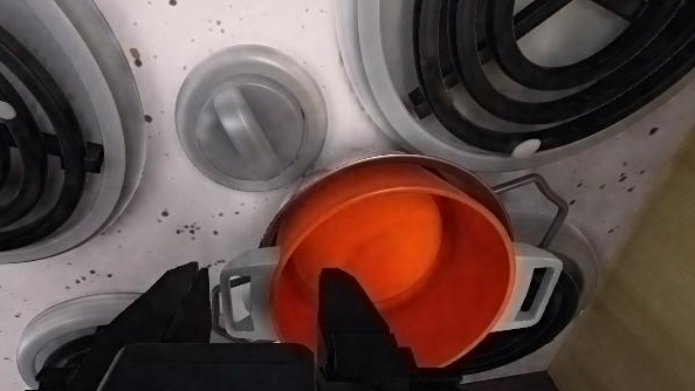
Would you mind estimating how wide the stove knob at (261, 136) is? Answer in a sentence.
From the image, the width of the stove knob at (261, 136) is estimated at 3.6 cm.
